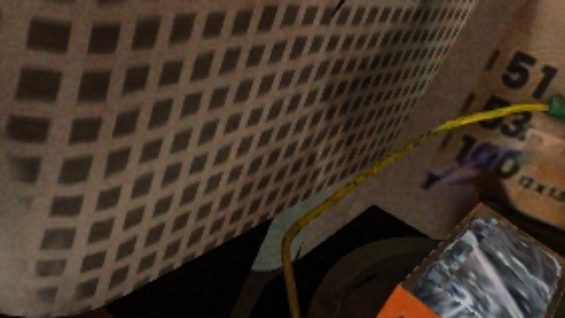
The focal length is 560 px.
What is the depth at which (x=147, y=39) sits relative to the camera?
0.134 meters

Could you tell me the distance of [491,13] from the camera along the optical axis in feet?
1.206

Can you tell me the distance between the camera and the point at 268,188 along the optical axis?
0.233m

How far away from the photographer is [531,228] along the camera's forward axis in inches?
17.04

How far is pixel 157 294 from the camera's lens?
343 millimetres

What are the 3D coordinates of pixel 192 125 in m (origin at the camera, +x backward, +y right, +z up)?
(-0.167, -0.026, 0.010)

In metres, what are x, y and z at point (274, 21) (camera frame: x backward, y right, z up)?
(-0.171, -0.002, 0.041)

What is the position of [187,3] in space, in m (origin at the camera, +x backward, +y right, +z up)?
(-0.138, -0.023, 0.038)

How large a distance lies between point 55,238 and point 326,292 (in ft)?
0.604

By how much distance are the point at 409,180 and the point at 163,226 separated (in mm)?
287

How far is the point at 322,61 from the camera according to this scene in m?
0.210

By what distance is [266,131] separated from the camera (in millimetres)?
205

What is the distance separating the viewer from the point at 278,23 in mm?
173

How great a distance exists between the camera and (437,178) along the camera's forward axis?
0.430 metres
